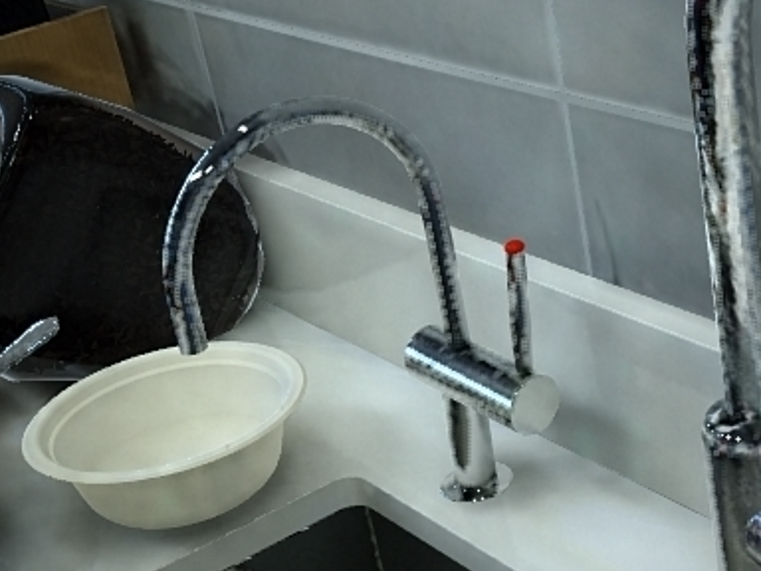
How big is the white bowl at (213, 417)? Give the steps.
Actual size: about 13.5 cm
Opposite edges: (45, 474), (301, 401)
Apparent size = sqrt((301 - 45)^2 + (474 - 401)^2) = 266 px
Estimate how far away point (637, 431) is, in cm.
81.5
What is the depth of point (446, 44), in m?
0.848
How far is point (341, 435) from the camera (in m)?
0.930
